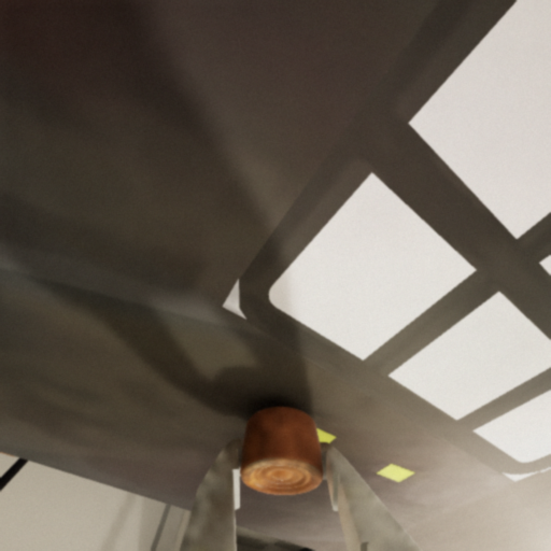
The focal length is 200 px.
Of the two, the brown round wooden block seen at 288,451 and the spot at pixel 539,526, the farther is the spot at pixel 539,526.
The spot at pixel 221,106 has a depth from the camera of 51 mm.
Measured from the camera, the spot at pixel 87,222 is 63 mm away.
The brown round wooden block seen at 288,451 and the spot at pixel 17,518 sit about 1989 mm from each other.
From the viewpoint of this photo, the spot at pixel 199,239 is 64 mm away.
The 3D distance between the spot at pixel 87,222 and the spot at pixel 539,526 comes to 322 mm.
